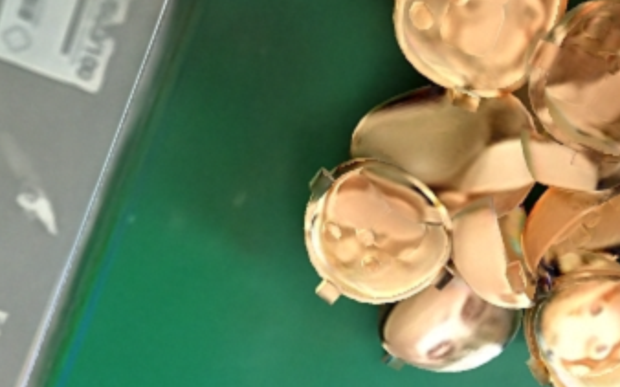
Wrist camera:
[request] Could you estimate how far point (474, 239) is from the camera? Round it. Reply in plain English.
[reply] Estimated at 0.26 m.
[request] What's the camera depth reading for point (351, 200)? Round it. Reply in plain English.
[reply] Approximately 0.27 m.
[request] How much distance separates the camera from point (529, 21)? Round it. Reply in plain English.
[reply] Roughly 0.25 m from the viewpoint.
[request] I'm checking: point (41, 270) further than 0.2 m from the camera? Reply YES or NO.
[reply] YES
